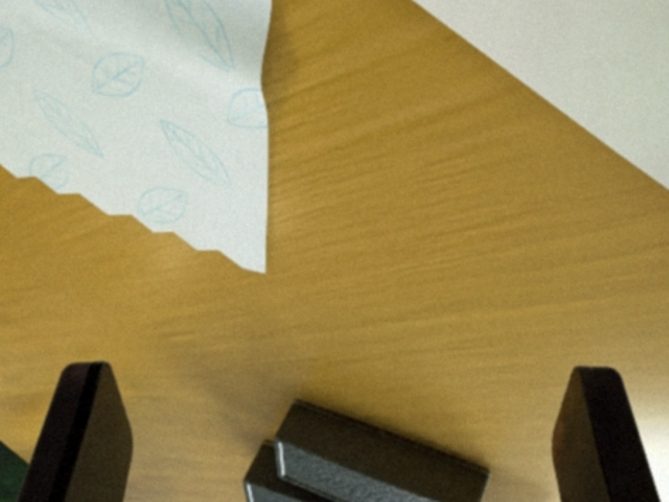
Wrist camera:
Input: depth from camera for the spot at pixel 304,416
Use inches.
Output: 17.7 in.
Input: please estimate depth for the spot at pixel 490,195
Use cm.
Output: 29.1 cm.
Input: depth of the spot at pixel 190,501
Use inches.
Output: 26.0 in.
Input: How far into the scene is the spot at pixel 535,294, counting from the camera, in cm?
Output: 31.8 cm.
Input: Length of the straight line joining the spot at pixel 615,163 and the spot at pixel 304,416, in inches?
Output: 10.0 in.
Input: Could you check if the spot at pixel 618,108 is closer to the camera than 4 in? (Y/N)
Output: N.
